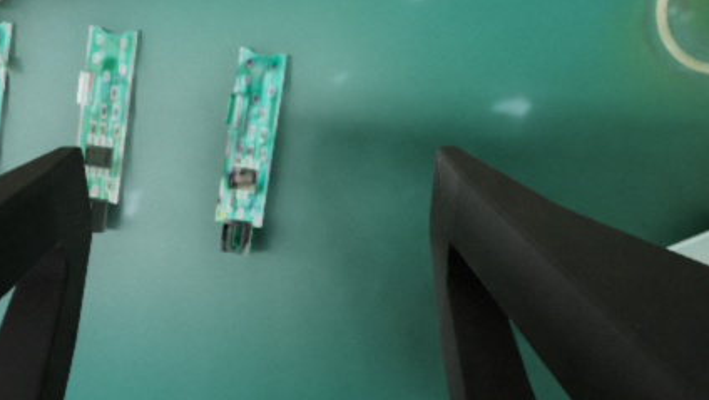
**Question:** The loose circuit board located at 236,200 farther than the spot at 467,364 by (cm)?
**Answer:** ~5.5 centimeters.

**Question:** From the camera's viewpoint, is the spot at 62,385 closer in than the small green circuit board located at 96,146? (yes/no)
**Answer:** Yes.

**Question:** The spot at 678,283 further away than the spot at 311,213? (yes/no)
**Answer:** No.

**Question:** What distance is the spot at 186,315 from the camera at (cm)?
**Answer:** ~17.1 centimeters.

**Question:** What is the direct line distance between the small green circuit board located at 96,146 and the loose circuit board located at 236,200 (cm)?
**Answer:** ~2.7 centimeters.

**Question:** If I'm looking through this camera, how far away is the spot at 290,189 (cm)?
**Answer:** ~16.9 centimeters.

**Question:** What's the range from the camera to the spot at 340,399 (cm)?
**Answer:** ~17.5 centimeters.

